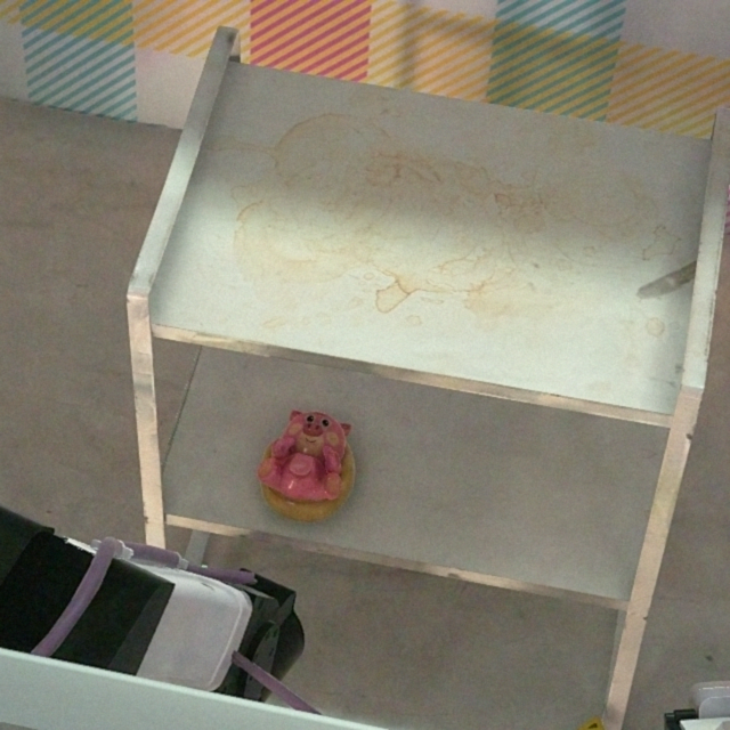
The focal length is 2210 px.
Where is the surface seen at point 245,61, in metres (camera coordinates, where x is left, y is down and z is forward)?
(0.087, -0.222, 1.614)

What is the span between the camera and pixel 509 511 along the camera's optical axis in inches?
50.44

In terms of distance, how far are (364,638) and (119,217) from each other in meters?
0.396

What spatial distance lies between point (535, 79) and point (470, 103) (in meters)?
0.337

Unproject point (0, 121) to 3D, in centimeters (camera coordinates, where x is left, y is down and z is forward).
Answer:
(27.6, -18.5, 167.8)

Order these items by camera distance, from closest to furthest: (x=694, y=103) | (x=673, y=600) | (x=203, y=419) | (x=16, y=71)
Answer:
(x=203, y=419) → (x=673, y=600) → (x=694, y=103) → (x=16, y=71)

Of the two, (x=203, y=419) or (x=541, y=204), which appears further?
(x=203, y=419)

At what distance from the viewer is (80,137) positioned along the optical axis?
5.481 feet

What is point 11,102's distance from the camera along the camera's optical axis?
1691 mm

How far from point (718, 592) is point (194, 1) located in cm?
55.6

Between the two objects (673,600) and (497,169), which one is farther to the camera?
(673,600)

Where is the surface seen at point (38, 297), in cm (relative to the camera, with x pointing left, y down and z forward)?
(23.2, -4.8, 157.3)

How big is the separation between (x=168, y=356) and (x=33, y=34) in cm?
27.8

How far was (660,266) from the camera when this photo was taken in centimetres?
117.2

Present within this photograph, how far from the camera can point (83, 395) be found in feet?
4.991

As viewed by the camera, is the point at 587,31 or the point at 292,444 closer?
the point at 292,444

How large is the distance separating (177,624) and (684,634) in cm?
48.2

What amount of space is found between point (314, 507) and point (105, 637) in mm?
350

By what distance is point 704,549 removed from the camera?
146.3cm

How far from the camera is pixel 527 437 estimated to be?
131.4 centimetres

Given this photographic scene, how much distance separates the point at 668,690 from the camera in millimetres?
1396

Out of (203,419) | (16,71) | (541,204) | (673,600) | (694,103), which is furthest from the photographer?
(16,71)

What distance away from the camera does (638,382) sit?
1124 mm
